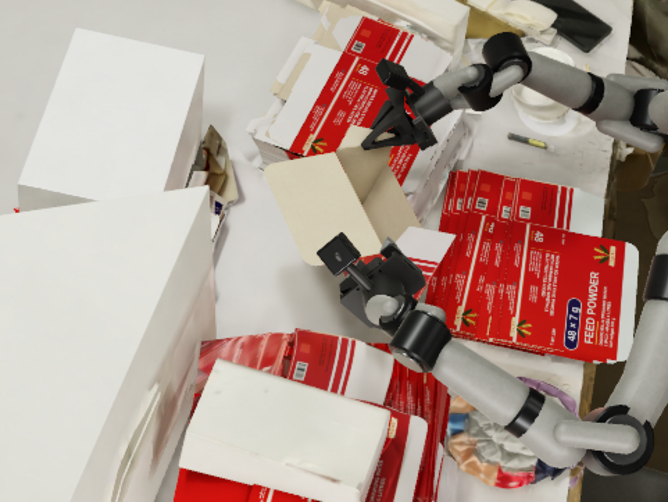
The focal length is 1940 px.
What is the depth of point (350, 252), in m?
2.532
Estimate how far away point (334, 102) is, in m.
3.110
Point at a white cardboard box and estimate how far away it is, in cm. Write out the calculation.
Position in the image: (311, 434)
Opposite edges: (194, 410), (376, 466)
Size in the image = √((376 − 194)² + (466 − 410)²) = 190 px
Physical size ≈ 25.0 cm
Distance from the camera = focal length × physical size / size in the image = 1940 × 25.0 / 190 = 255.3 cm
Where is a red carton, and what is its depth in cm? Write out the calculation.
Position in the image: (556, 280)
Opposite edges: (507, 261), (637, 278)
Size in the image = √((637 − 507)² + (278 − 261)²) = 131 px
Physical size ≈ 20.8 cm
Distance from the camera = focal length × physical size / size in the image = 1940 × 20.8 / 131 = 308.0 cm
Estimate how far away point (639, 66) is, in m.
3.687
